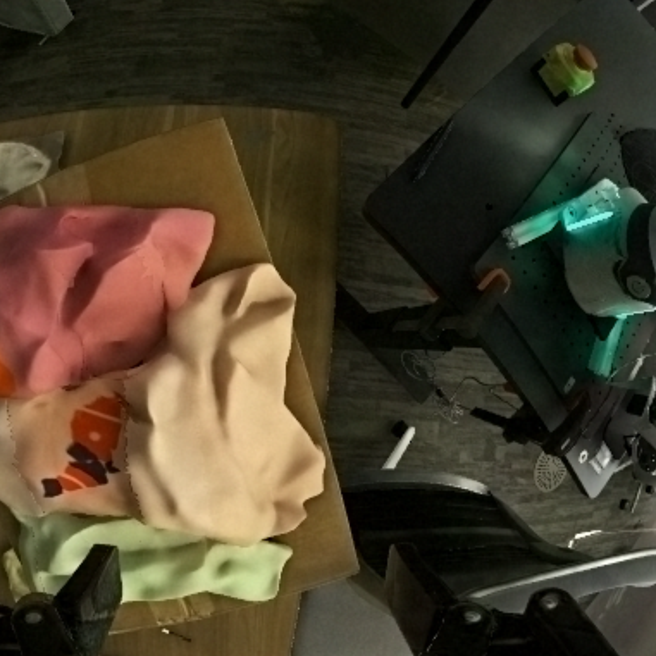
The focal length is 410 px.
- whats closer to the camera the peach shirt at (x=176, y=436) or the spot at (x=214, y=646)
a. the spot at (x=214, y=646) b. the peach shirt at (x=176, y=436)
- b
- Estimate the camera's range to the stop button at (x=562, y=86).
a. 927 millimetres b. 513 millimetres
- b
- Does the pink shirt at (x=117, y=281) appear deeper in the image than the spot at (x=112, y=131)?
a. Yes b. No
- b
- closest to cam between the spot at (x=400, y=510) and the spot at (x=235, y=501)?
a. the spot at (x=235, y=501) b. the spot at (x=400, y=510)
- a
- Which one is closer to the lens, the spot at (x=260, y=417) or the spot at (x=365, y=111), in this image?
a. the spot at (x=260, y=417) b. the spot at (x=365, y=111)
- a
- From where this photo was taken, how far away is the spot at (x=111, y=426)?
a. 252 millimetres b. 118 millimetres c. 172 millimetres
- a
